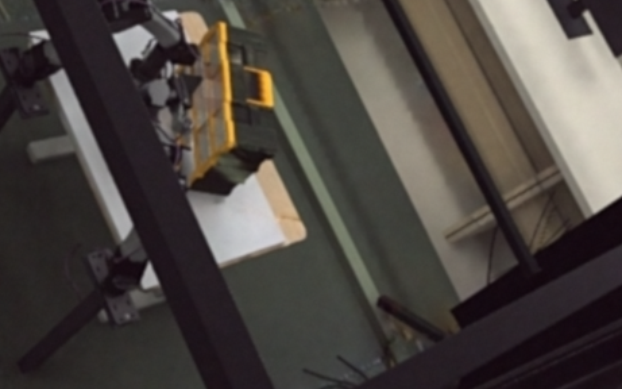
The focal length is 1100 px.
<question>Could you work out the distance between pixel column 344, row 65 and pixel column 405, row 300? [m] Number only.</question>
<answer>1.06</answer>
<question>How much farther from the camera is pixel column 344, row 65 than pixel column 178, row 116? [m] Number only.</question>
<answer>1.80</answer>
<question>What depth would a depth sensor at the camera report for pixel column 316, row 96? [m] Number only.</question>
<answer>4.51</answer>
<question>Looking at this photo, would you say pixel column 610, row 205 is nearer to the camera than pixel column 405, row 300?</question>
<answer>yes</answer>
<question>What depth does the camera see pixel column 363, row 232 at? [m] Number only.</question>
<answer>4.33</answer>
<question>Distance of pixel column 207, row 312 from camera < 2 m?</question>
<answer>yes</answer>
